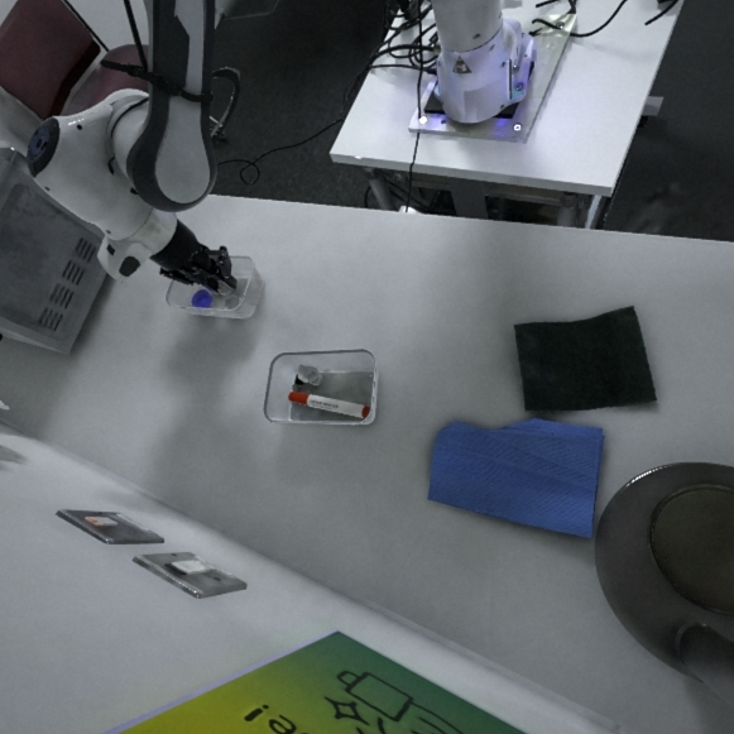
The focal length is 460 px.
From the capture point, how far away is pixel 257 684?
0.30 m

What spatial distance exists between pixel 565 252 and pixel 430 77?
0.64 m

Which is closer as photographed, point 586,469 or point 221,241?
point 586,469

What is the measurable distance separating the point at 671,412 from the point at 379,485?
1.199 feet

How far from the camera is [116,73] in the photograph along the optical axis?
6.665ft

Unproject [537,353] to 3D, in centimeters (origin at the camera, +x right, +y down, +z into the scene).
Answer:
(21.9, -1.7, 60.4)

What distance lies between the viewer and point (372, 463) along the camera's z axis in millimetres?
647

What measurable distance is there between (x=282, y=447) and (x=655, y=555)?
1.604 feet

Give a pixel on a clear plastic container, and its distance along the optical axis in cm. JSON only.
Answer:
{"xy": [348, 378], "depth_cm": 70.2}

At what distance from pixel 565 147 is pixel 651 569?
0.74m

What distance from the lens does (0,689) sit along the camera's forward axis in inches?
8.20

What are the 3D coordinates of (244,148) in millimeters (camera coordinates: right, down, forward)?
(-622, -1100, 2353)

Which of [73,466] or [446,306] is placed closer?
[446,306]

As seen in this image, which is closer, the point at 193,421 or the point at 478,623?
the point at 478,623

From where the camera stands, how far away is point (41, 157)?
51.8 centimetres

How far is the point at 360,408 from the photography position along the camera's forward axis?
656mm

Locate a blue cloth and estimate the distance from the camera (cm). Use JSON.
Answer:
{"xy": [483, 461], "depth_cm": 59.1}

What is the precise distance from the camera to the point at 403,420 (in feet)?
2.14

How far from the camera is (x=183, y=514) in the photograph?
704mm
